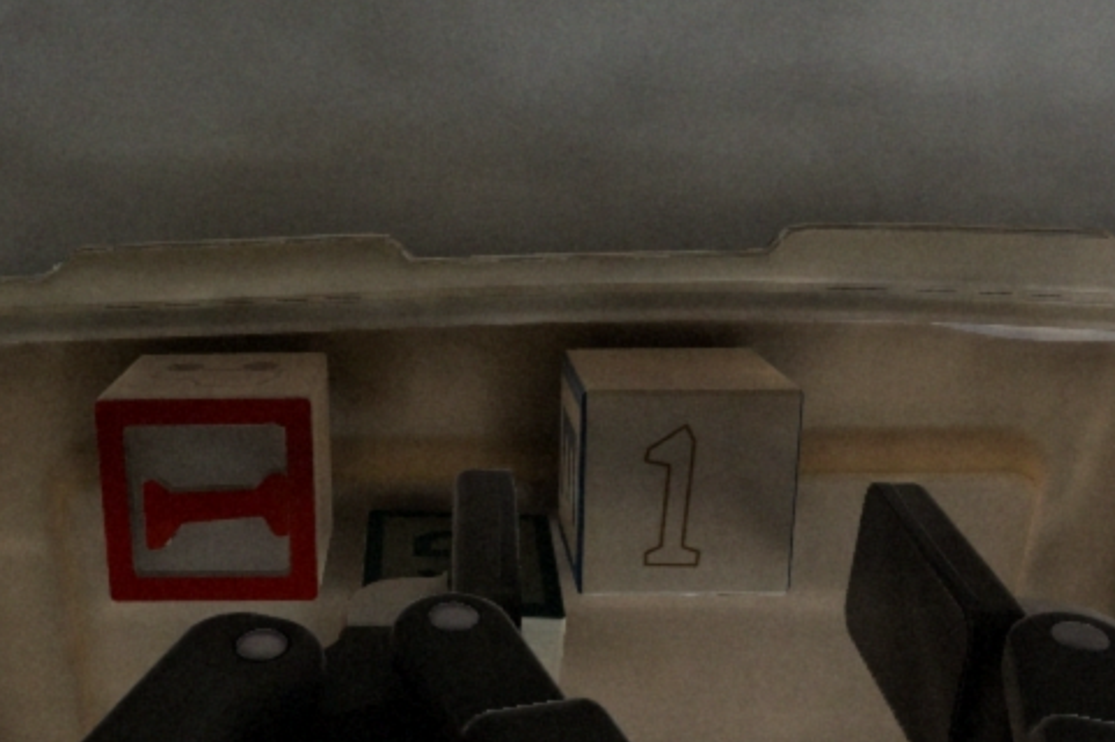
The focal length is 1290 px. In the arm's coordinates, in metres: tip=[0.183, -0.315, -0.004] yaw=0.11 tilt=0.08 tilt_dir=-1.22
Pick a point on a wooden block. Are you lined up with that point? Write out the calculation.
Wooden block: pixel (647, 476)
Spot straight below the gripper: (664, 510)
Offset right in the picture ~ -0.004 m
Offset up in the picture ~ 0.004 m
Picture right, in the arm's axes = (cos(yaw), sin(yaw)) = (cos(0.11), sin(0.11)) = (0.994, 0.110)
Picture up, in the arm's axes = (-sin(yaw), cos(yaw)) = (-0.110, 0.994)
Move = offset right * picture right + offset up * picture up = -0.004 * (0.994, 0.110) + 0.004 * (-0.110, 0.994) = (-0.004, 0.004) m
New position = tip + move = (0.183, -0.315) + (-0.004, 0.004) = (0.179, -0.311) m
Distance to move = sqrt((-0.004)**2 + 0.004**2) = 0.006 m
Lined up (within 0.02 m)? 0.006 < 0.02, so yes
